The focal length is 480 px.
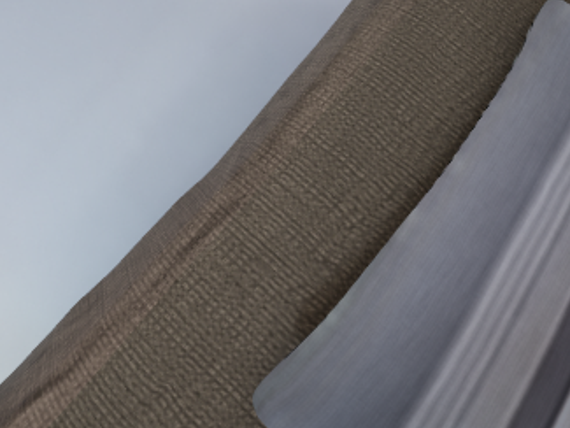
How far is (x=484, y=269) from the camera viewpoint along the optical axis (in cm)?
28.1

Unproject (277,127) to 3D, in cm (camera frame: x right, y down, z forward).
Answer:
(-0.3, -6.8, 37.9)

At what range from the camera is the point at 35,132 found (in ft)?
1.63

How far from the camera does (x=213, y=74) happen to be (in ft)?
1.82

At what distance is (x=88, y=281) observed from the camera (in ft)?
1.87

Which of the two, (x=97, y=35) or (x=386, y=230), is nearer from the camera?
(x=386, y=230)

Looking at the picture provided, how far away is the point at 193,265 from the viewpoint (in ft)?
1.17

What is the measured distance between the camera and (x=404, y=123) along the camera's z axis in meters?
0.35

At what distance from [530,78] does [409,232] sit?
144 millimetres

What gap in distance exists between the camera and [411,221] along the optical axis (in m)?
0.29

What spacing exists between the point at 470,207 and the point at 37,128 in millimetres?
404

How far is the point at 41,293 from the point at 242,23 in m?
0.35

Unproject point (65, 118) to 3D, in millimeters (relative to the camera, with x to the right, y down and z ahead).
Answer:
(-201, -94, 504)

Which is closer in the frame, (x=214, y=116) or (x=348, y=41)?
(x=348, y=41)

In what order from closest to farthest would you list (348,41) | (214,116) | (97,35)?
1. (348,41)
2. (97,35)
3. (214,116)

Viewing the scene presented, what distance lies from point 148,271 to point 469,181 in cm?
23.4

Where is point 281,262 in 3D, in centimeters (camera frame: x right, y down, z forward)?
(0.0, 3.2, 34.2)

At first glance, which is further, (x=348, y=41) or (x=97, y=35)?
(x=97, y=35)

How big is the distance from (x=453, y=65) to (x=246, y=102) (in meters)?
0.29

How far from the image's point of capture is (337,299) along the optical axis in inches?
13.16

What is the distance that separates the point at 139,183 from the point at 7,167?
11.3cm

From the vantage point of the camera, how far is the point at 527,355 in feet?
0.89

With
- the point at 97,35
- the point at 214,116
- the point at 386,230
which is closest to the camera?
the point at 386,230
